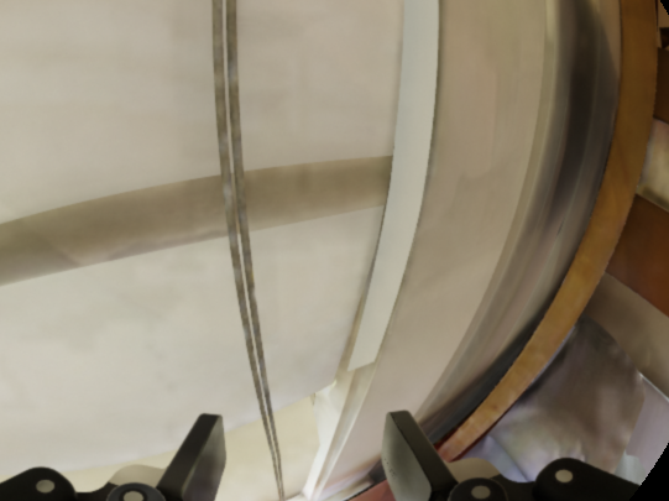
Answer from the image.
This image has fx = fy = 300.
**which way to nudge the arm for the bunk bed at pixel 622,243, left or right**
right

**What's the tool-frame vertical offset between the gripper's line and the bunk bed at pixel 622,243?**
5.7 centimetres up

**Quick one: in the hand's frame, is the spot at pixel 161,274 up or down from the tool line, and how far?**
5.0 centimetres up

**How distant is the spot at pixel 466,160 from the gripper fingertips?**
about 15.2 centimetres

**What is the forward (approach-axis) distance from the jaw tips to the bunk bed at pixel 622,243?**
about 9.1 centimetres

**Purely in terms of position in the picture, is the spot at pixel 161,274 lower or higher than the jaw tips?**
higher

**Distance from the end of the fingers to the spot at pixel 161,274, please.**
about 7.5 centimetres

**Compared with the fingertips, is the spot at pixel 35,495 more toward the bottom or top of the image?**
bottom

